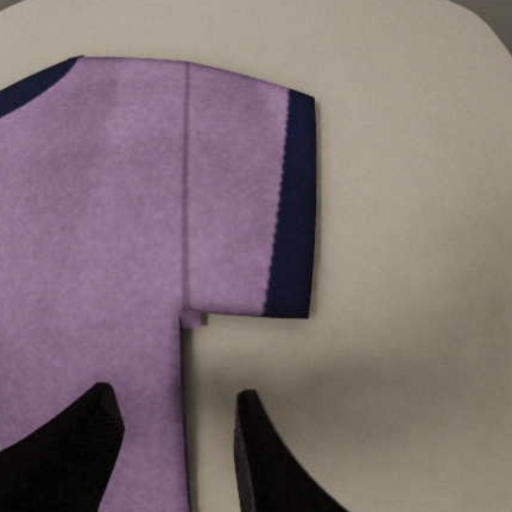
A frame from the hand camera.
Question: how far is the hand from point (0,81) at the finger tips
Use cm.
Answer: 22.2cm

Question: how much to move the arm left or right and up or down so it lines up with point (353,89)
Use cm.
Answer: right: 9.0cm, up: 12.3cm

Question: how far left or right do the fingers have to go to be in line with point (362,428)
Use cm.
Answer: right: 7.7cm

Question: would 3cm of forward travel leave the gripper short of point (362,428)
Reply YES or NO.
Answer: NO

